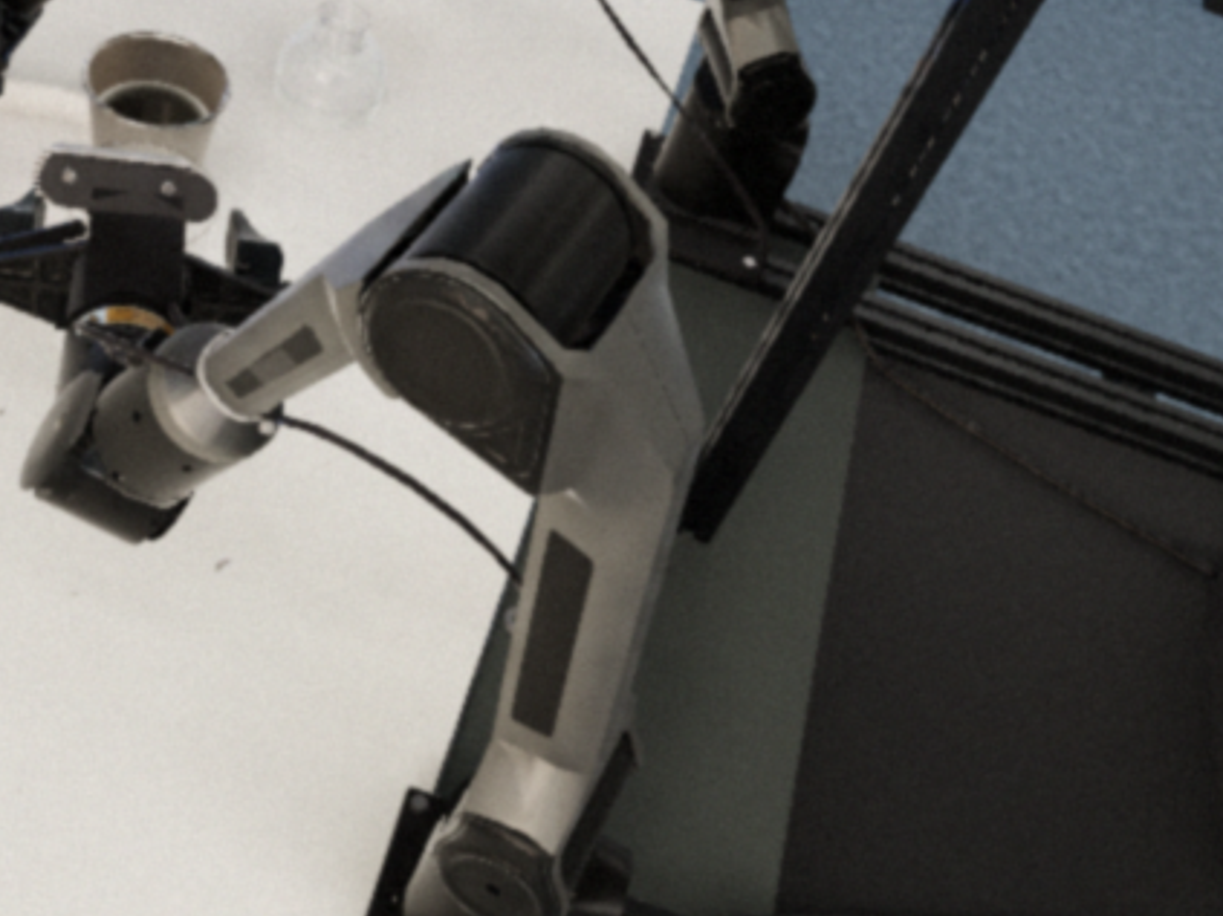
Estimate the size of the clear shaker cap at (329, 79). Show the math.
Physical size: about 9.5 cm
Edge pixels: (329, 0), (329, 132)
Apparent size = 132 - 0 = 132 px
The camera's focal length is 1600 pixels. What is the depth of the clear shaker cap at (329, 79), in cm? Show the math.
Distance = focal length * physical size / apparent size = 1600 * 9.5 / 132 = 115.2 cm
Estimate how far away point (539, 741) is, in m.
0.64
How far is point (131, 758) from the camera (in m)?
0.83
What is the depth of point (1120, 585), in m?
1.11
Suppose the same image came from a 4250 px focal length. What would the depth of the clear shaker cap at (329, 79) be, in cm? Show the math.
Distance = focal length * physical size / apparent size = 4250 * 9.5 / 132 = 305.9 cm
